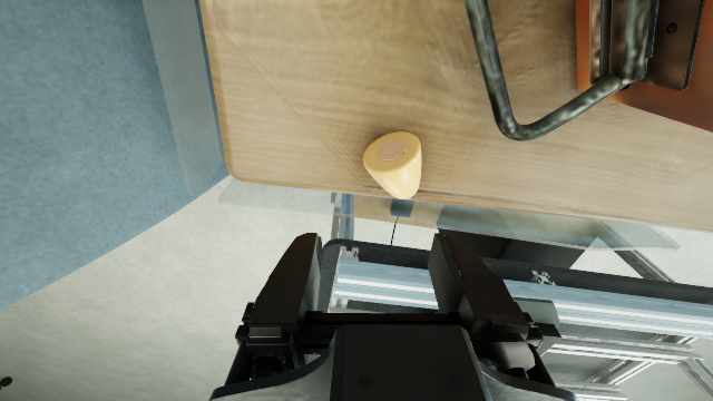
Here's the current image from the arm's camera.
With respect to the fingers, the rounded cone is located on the right.
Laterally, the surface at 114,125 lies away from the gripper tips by 17.5 centimetres left.
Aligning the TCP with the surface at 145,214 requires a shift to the left.
